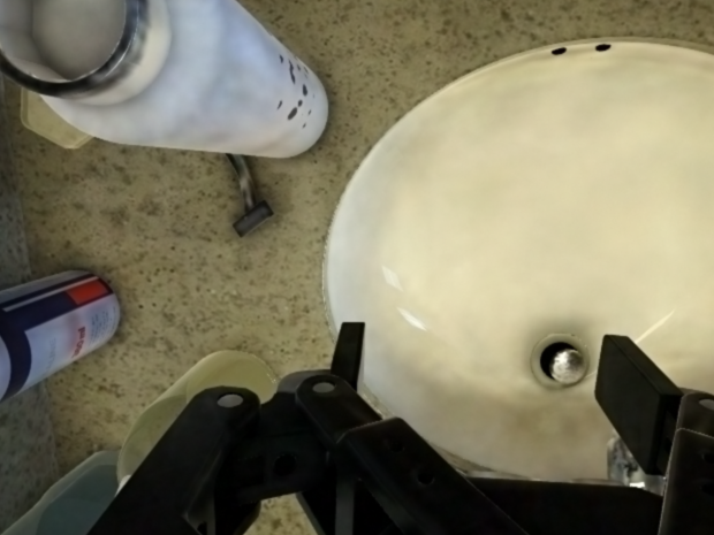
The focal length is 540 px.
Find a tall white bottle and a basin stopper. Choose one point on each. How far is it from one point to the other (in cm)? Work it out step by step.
Tall white bottle: at (265, 86), depth ≈ 24.0 cm
Basin stopper: at (566, 372), depth ≈ 56.2 cm
Offset across the image ≈ 30.9 cm
Depth offset = 56.2 - 24.0 = 32.2 cm
Straight-line distance = √(offset across the image² + depth offset²) = √(30.9² + 32.2²) = 44.6 cm
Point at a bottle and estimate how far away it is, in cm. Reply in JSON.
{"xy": [46, 335], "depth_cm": 34.2}
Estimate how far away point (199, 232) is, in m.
0.416
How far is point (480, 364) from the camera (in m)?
0.566
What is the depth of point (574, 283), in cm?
56.1
